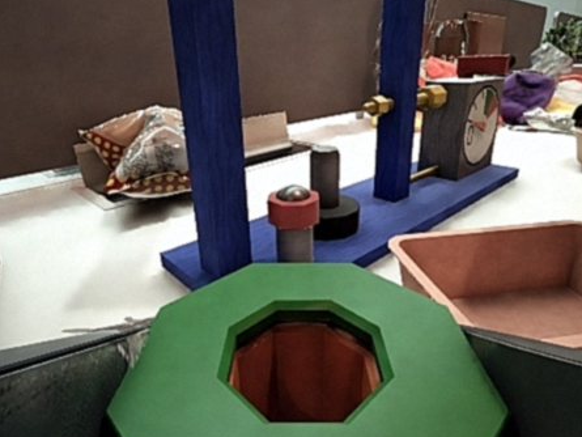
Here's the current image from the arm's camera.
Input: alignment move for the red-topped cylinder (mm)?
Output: 8 to the left, then 22 up
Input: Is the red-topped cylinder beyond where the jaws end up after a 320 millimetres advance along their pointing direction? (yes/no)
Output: No
